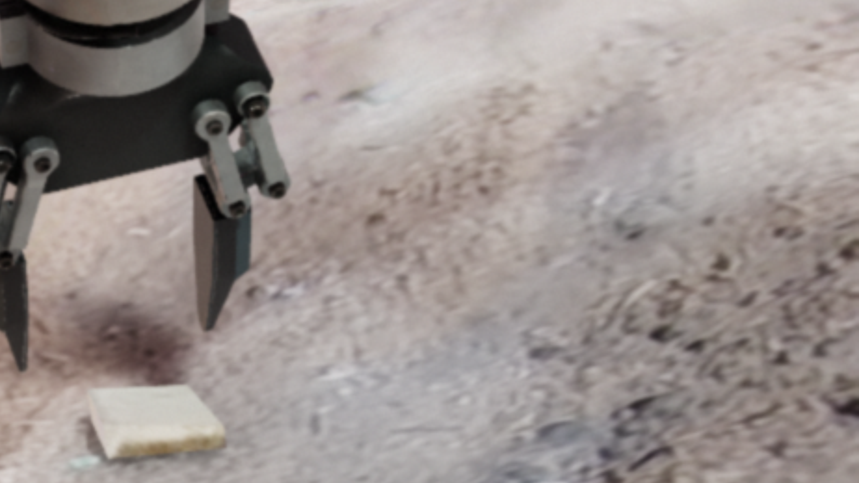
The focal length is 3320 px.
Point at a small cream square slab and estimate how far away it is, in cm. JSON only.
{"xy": [140, 407], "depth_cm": 108.3}
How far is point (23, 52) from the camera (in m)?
0.940
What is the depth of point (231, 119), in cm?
98.0
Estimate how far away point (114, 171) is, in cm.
98.1
